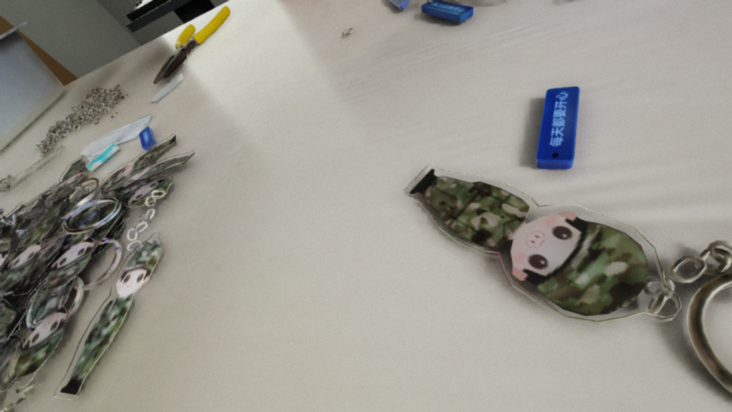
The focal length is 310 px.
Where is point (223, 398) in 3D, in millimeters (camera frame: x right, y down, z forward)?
(-39, 52, 84)

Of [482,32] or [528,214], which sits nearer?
[528,214]

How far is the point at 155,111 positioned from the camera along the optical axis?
252mm

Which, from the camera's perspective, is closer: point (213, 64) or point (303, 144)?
point (303, 144)

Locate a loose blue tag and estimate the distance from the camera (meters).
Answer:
(562, 131), 0.085 meters

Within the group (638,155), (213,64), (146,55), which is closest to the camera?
(638,155)

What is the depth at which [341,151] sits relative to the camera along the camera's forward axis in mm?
125

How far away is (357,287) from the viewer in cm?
8.7

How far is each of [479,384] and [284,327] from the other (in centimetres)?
5.3

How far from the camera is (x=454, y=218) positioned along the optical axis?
0.271 ft

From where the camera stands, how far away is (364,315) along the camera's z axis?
0.081 m

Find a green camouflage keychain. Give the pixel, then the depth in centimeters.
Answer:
(599, 275), 6.0 centimeters

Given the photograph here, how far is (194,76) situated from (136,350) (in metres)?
0.236

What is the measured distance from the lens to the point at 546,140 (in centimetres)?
8.6

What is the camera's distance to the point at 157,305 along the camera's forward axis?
0.116m

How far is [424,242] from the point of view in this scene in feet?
0.284

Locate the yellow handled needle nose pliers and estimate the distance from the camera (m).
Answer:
(206, 31), 0.316 m

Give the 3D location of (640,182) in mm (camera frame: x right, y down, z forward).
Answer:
(65, -6, 73)

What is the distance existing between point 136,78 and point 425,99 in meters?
0.376

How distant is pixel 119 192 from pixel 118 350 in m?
0.094
